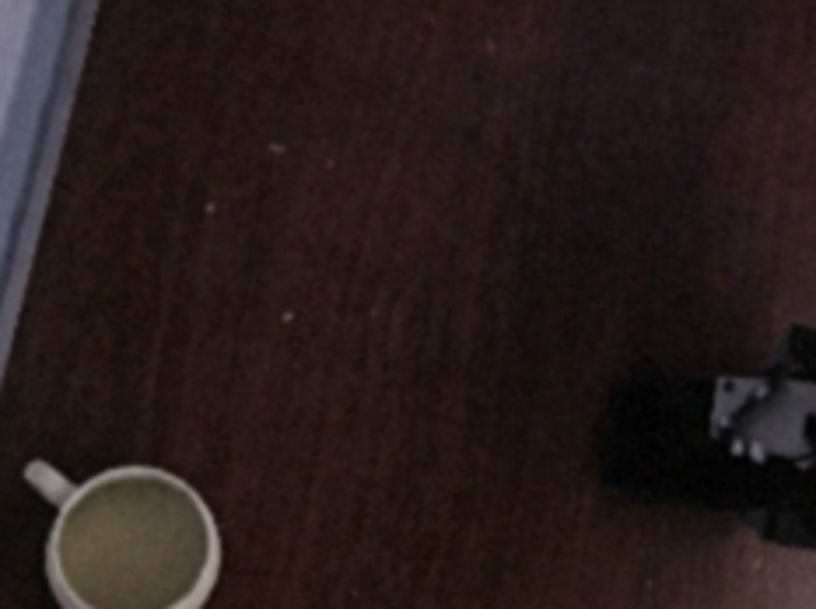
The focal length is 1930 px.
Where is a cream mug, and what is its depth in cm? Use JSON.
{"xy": [106, 575], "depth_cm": 117.7}
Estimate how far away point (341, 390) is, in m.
1.241
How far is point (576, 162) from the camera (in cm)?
131.3
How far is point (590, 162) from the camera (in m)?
1.315
